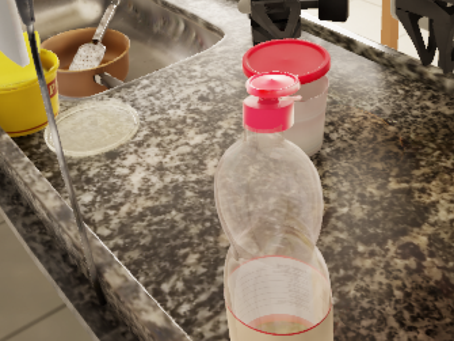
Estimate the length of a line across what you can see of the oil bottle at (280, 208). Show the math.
Physical size ≈ 7.2 cm
Endpoints: (218, 214), (323, 204)
Size in the image = √((323 − 218)² + (214 − 204)²) = 105 px
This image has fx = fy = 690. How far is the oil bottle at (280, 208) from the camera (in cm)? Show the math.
Distance from the camera = focal length × physical size ÷ size in the image = 690 × 7.2 ÷ 105 = 47.3 cm
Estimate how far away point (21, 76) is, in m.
0.928
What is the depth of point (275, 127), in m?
0.441
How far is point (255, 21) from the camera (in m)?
0.934
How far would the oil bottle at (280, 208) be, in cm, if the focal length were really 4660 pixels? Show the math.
Distance from the camera = focal length × physical size ÷ size in the image = 4660 × 7.2 ÷ 105 = 319.5 cm
